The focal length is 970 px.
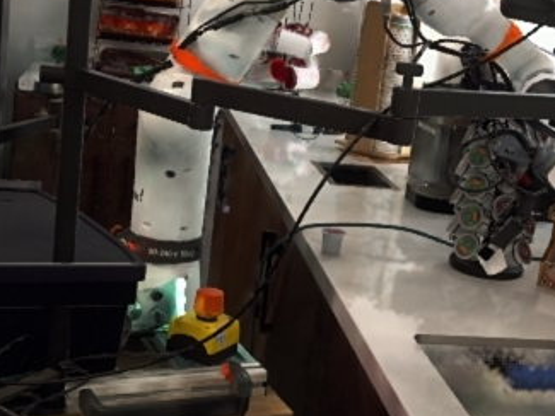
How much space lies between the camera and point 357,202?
2303 mm

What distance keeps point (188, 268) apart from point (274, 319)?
2.630ft

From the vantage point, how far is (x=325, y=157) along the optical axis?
9.244 ft

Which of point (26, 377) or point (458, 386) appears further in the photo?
point (458, 386)

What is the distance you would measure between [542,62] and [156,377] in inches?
30.69

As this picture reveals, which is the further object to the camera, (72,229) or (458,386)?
(458,386)

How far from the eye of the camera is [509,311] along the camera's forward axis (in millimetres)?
1626

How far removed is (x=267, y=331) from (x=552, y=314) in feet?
2.70

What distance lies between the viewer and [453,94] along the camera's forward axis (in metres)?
0.90

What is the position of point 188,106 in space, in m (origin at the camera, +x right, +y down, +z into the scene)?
(-0.091, -0.105, 1.009)

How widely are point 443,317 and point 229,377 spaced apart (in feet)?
1.32

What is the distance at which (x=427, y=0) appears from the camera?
1416 mm

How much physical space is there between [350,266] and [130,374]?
57.4cm

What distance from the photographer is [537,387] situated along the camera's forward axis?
1529 mm

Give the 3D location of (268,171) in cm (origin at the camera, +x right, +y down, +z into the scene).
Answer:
(-2.1, -9.6, 253.4)

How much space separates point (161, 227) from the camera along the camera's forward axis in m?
1.47

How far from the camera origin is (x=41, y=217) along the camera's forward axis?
4.740 feet

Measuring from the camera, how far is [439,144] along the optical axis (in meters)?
2.51

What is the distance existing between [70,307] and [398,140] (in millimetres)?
567

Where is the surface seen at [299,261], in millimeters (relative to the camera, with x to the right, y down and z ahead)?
(47, 112, 2018)
